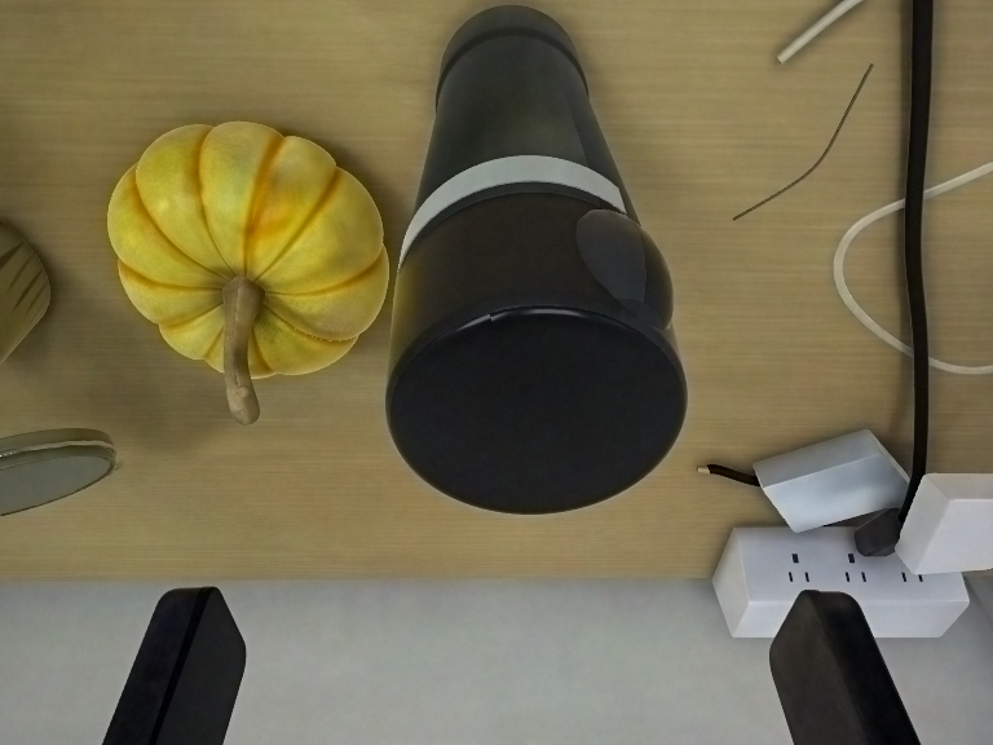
For the fingertips to be even with the black cable seen at column 921, row 40, the arm must advance 9.9 inches.
The surface at column 401, row 418 lies roughly 1.6 inches from the fingertips.
To be in line with the white cables seen at column 828, row 18, the fingertips should slide 5.6 inches to the right.
The lateral move that lines the hand up with the beige canister seen at column 36, row 474 is 9.0 inches to the left.
For the fingers to line up with the black cable seen at column 921, row 40, the hand should shift 7.3 inches to the right.
Lining my fingers up with the white box seen at column 799, row 488 takes a sideways move of 8.3 inches to the right.
